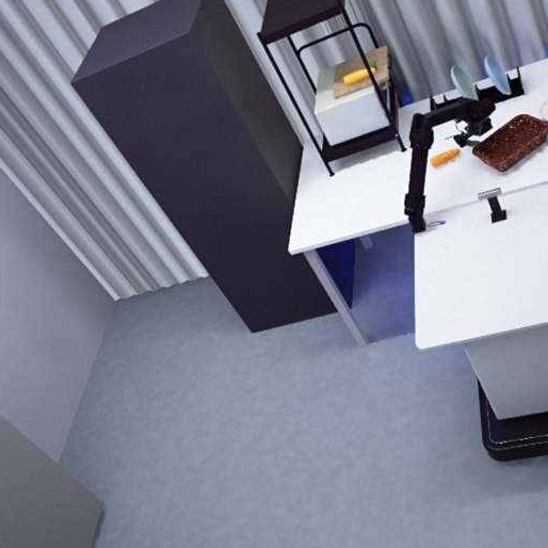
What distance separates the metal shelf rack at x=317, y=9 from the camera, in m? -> approximately 3.17 m
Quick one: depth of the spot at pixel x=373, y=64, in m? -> approximately 3.43 m
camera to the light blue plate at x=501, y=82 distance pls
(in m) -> approximately 3.51 m
